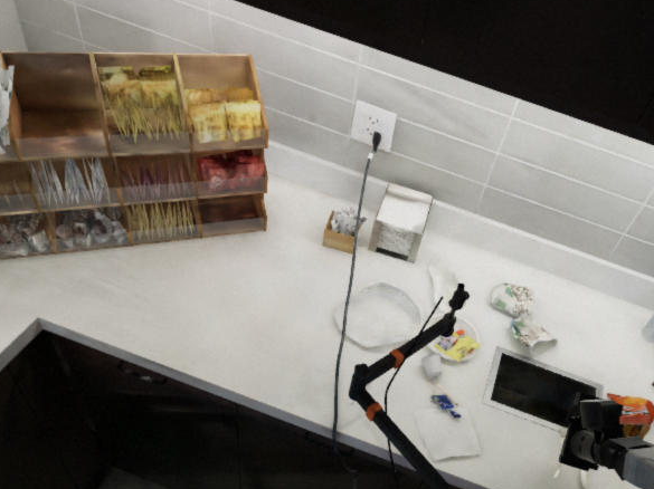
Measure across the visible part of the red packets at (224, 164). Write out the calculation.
True span ≈ 15.1 cm
Edges: (198, 167), (261, 162)
Span in pixels = √((261 − 198)² + (167 − 162)²) = 63 px
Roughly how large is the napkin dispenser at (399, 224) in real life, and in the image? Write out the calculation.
True span ≈ 19.9 cm
Edges: (390, 256), (410, 188)
Span in pixels = √((410 − 390)² + (256 − 188)²) = 71 px
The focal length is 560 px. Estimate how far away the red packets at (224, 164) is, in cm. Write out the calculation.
Distance = focal length × true span ÷ span in pixels = 560 × 15.1 ÷ 63 = 134.2 cm
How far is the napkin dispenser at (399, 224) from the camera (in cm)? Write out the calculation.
Distance = focal length × true span ÷ span in pixels = 560 × 19.9 ÷ 71 = 157.0 cm
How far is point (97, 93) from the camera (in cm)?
117.1
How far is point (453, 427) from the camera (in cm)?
124.9
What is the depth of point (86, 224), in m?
1.330
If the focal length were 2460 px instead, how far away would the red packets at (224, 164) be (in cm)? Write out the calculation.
Distance = focal length × true span ÷ span in pixels = 2460 × 15.1 ÷ 63 = 589.6 cm
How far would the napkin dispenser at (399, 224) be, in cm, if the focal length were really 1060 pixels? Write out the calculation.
Distance = focal length × true span ÷ span in pixels = 1060 × 19.9 ÷ 71 = 297.1 cm
